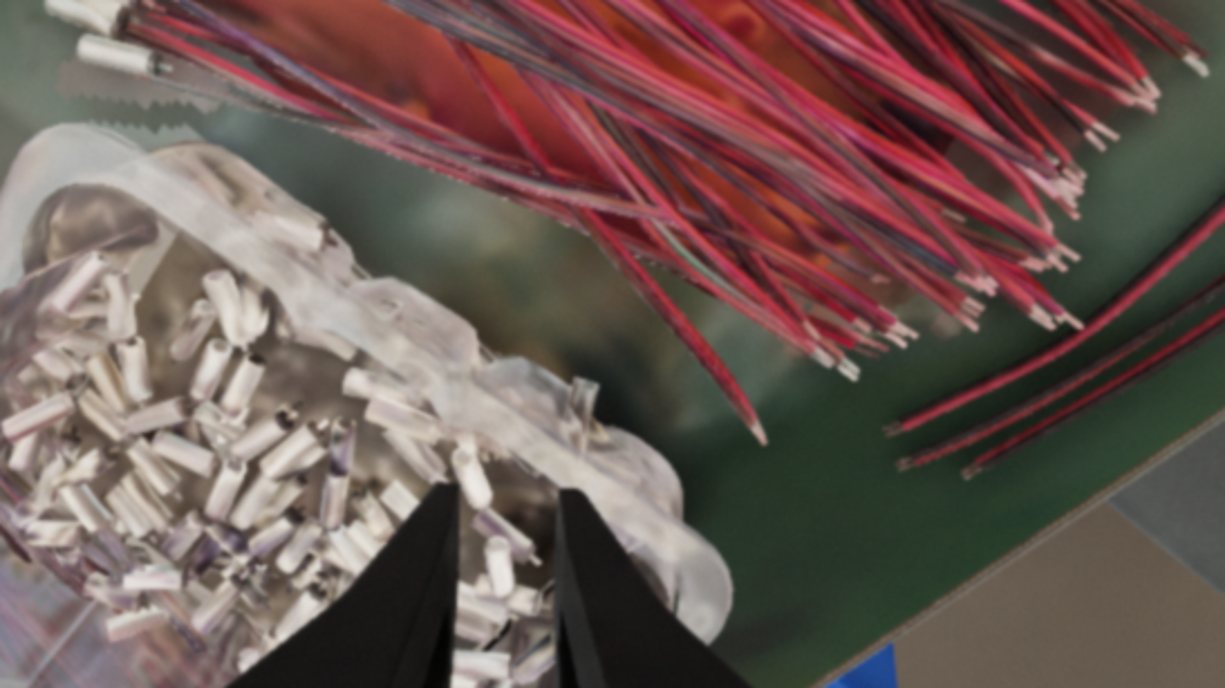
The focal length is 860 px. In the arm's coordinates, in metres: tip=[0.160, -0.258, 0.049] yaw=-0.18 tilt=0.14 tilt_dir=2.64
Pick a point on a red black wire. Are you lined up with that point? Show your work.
Red black wire: pixel (1172, 258)
Going straight down, the gripper lands at: (556, 316)
Gap right in the picture ≈ 0.104 m
Gap up in the picture ≈ 0.023 m
Picture right, in the arm's axes = (cos(yaw), sin(yaw)) = (cos(-0.18), sin(-0.18)) = (0.984, -0.179)
Picture up, in the arm's axes = (-sin(yaw), cos(yaw)) = (0.179, 0.984)
Move = gap right · picture right + gap up · picture up = 0.104 · (0.984, -0.179) + 0.023 · (0.179, 0.984) = (0.106, 0.004) m
Target = tip + move = (0.160, -0.258) + (0.106, 0.004) = (0.266, -0.254) m
Length of the move = √(0.106² + 0.004²) = 0.106 m
Lined up (within 0.02 m)? 0.106 ≥ 0.02, so no
